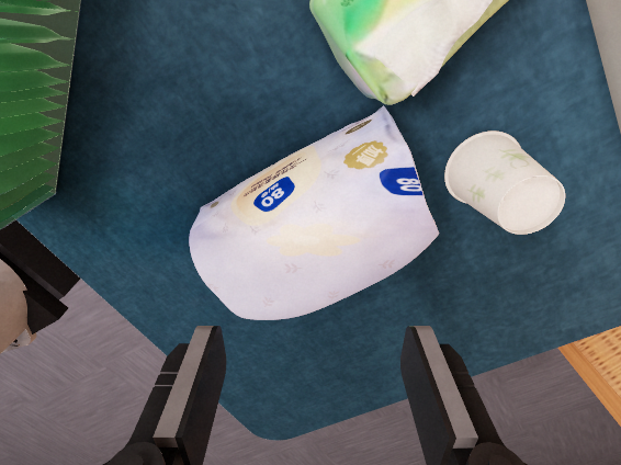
the white paper cup at (475, 162)–the spot at (358, 307) distance:
21.5 cm
lens-to-white paper cup at (475, 162) distance:
30.8 cm
Distance (the lavender tissue pack at (277, 250), the spot at (97, 321)):
150.2 cm
real distance the spot at (288, 33) to the spot at (467, 155):
18.9 cm
closest between the spot at (467, 155) and the spot at (358, 307):
the spot at (467, 155)
the lavender tissue pack at (277, 250) depth (from camera):
26.7 cm
estimated 3D distance, the spot at (575, 31) to the spot at (36, 217):
53.0 cm
the spot at (575, 31) range from camera:
28.9 cm
